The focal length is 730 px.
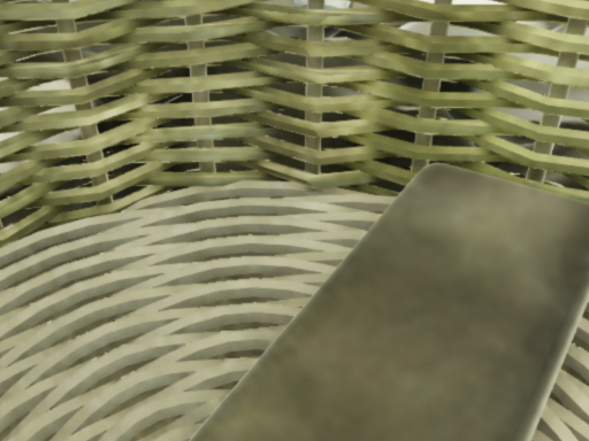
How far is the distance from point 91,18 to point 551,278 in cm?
10.1

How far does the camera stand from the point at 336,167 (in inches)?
7.43

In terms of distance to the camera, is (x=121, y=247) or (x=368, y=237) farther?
(x=121, y=247)

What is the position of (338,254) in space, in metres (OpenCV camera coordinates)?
(0.009, 0.007, 0.142)

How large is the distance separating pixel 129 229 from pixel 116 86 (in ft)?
0.097

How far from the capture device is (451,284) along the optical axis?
109 mm

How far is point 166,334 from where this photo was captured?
5.00 inches

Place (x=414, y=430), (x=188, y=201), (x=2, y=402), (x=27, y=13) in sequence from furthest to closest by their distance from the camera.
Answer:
(x=188, y=201) → (x=27, y=13) → (x=2, y=402) → (x=414, y=430)

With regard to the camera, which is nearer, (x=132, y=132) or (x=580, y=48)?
(x=580, y=48)

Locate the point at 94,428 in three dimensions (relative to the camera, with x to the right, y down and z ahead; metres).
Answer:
(-0.030, 0.032, 0.111)

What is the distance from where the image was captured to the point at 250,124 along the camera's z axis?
0.159 m

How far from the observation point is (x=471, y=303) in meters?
0.105

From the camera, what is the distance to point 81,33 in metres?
0.142

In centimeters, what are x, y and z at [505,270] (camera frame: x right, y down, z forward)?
(3.2, 0.8, 11.1)

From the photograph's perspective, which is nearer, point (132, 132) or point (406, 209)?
point (406, 209)

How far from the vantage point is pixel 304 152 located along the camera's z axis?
6.23 inches

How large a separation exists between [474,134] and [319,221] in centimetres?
3.6

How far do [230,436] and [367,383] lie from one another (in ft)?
0.062

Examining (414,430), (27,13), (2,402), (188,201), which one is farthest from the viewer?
(188,201)

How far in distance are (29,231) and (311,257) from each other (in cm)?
5.9

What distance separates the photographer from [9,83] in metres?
0.142

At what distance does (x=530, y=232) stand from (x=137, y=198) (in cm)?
8.3

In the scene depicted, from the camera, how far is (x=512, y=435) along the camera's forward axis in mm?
89
